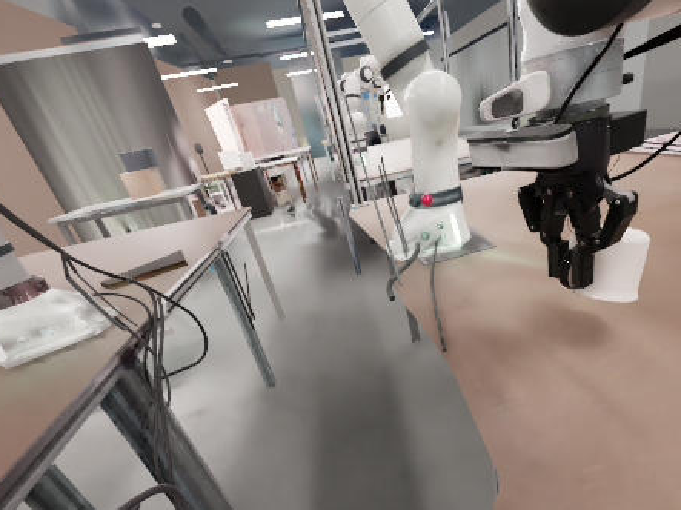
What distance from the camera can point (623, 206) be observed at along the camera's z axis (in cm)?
27.5

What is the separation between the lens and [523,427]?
321 mm

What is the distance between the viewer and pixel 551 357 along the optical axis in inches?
15.49

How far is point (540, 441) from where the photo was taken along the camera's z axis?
0.990ft

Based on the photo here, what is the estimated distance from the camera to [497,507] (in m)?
0.265

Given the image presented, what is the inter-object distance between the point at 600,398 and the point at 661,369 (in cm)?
9.1

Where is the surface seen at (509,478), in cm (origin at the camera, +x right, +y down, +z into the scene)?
(15.8, 20.8, 28.2)

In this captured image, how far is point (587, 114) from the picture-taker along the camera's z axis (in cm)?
27.8

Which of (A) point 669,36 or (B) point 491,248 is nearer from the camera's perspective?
(A) point 669,36

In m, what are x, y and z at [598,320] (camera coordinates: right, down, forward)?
(0.378, 0.096, 0.426)

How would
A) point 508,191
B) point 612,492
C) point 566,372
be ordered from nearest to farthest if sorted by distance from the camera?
point 612,492 → point 566,372 → point 508,191

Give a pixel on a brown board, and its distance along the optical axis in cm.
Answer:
[143, 274], 114.4 cm

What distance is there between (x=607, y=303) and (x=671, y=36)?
1.149 ft

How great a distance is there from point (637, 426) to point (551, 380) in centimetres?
9.2

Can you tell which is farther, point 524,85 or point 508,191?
point 508,191

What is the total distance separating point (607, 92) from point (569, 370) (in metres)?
0.309

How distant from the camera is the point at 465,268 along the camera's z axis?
2.236 feet

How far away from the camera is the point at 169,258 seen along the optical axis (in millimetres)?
1240
